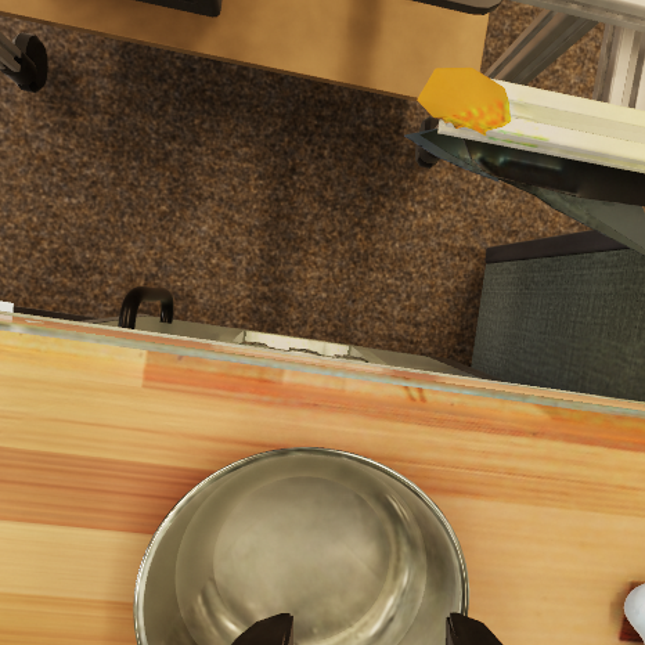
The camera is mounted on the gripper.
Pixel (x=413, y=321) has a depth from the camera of 31.8 inches.
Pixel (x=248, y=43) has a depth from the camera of 24.4 inches.
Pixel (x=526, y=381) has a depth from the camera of 25.7 inches.
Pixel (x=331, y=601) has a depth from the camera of 11.0 inches.
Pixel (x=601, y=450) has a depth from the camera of 11.3 inches.
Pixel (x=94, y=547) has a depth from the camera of 10.8 inches.
